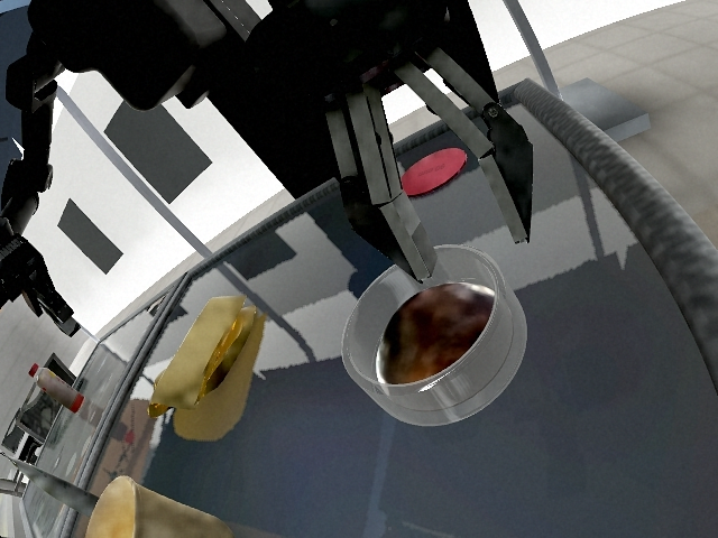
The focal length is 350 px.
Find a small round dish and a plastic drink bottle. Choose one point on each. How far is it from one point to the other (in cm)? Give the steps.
Small round dish: at (449, 354), depth ~ 18.3 cm
Plastic drink bottle: at (52, 386), depth ~ 63.3 cm
Difference across the image ~ 91.9 cm
Depth difference = 63.3 - 18.3 = 45.0 cm
Total distance = sqrt(difference across the image**2 + depth difference**2) = sqrt(91.9**2 + 45.0**2) = 102.3 cm
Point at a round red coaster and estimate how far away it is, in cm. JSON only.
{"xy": [436, 170], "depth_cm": 37.7}
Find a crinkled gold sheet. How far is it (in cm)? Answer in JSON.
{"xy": [199, 359], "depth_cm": 33.2}
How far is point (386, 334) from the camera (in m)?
0.224
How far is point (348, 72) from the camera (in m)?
0.113
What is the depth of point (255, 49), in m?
0.119
